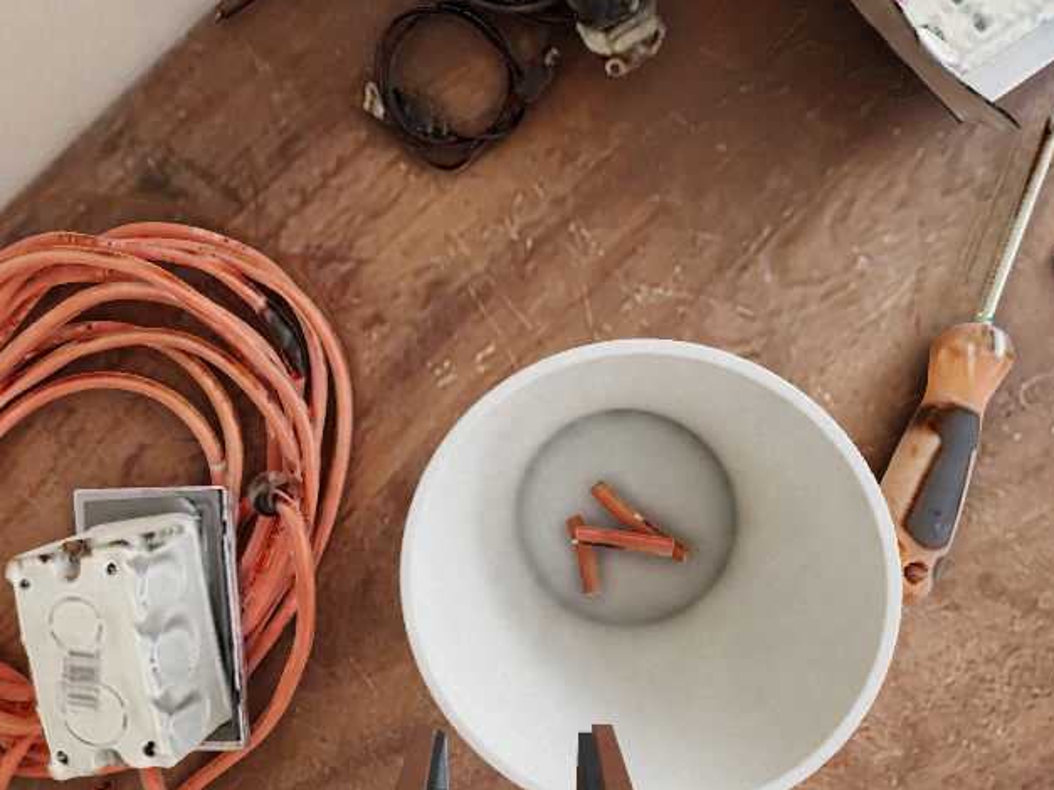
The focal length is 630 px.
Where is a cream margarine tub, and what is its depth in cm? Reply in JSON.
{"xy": [775, 510], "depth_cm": 23.4}
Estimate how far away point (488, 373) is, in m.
0.298
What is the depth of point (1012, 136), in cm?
26.2
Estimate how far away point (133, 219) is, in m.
0.319
